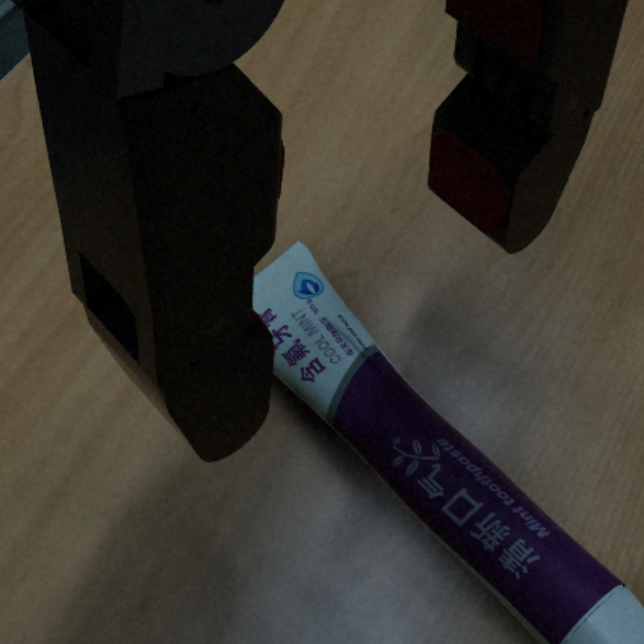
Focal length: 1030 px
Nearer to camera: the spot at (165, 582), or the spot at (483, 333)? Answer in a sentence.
Out of the spot at (165, 582) and the spot at (483, 333), closest to the camera is the spot at (165, 582).

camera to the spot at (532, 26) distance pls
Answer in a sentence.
Relative to the camera, the spot at (532, 26) sits at a depth of 271 mm.

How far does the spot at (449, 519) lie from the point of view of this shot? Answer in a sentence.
As far as I can tell, the spot at (449, 519) is 319 mm from the camera.

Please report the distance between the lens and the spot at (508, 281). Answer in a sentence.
The picture puts the spot at (508, 281) at a depth of 406 mm.

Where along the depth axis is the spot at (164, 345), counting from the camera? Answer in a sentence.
The range from the camera to the spot at (164, 345) is 243 mm.

